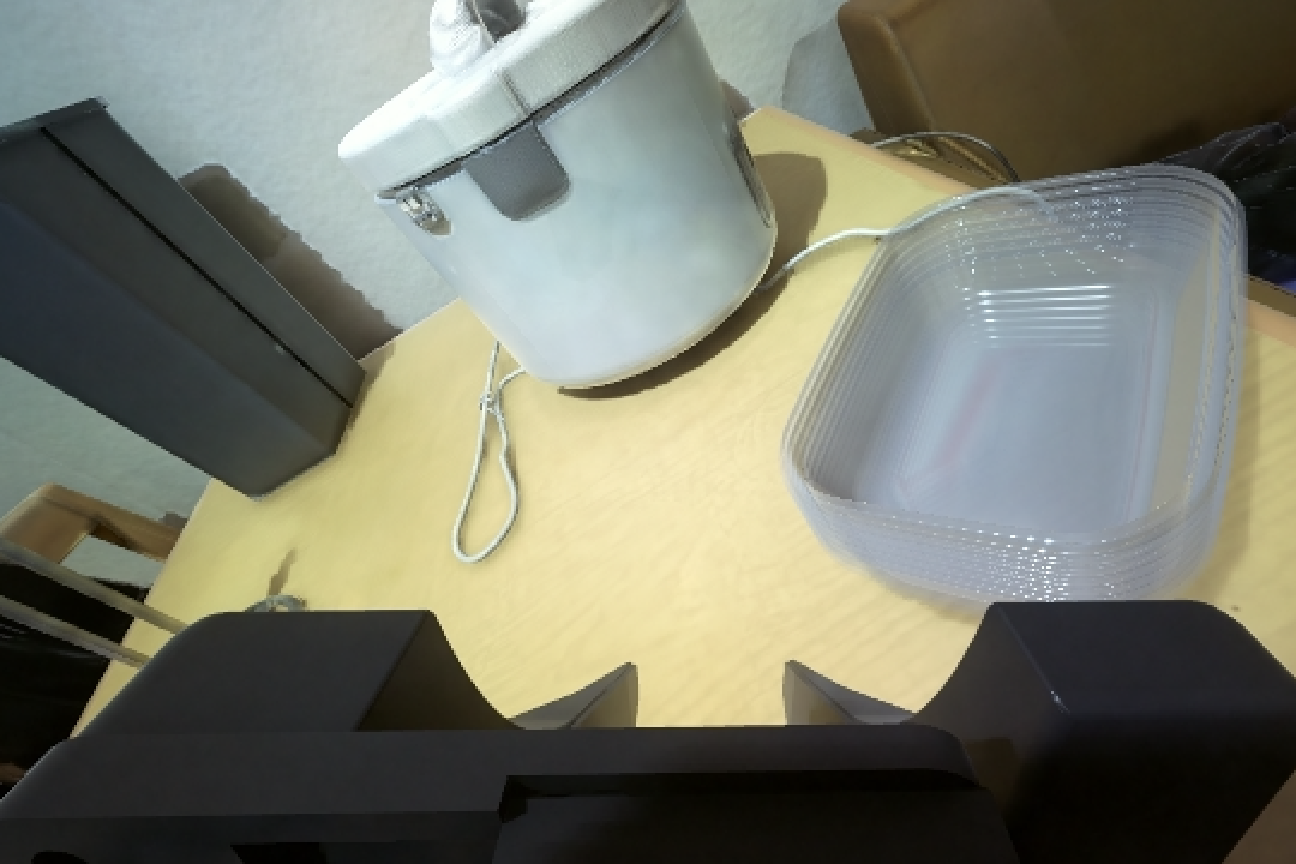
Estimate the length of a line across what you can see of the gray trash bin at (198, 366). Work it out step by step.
Real size: about 22.7 cm
Edge pixels: (52, 386), (220, 223)
Size in pixels = sqrt((220 - 52)^2 + (386 - 223)^2) = 234 px
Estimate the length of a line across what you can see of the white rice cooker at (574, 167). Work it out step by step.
Real size: about 23.9 cm
Edge pixels: (446, 281), (706, 50)
Size in pixels = sqrt((706 - 446)^2 + (281 - 50)^2) = 348 px
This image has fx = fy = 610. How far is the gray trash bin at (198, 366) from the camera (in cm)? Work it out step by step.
Distance = focal length * real size / size in pixels = 610 * 22.7 / 234 = 59.2 cm
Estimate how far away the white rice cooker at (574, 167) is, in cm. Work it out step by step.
Distance = focal length * real size / size in pixels = 610 * 23.9 / 348 = 41.9 cm
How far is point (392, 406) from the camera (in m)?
0.700
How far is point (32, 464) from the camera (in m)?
0.833
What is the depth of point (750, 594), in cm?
32.2
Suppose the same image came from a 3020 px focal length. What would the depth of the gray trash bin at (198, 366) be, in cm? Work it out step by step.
Distance = focal length * real size / size in pixels = 3020 * 22.7 / 234 = 293.0 cm
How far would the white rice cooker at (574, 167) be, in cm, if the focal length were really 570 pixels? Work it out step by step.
Distance = focal length * real size / size in pixels = 570 * 23.9 / 348 = 39.1 cm
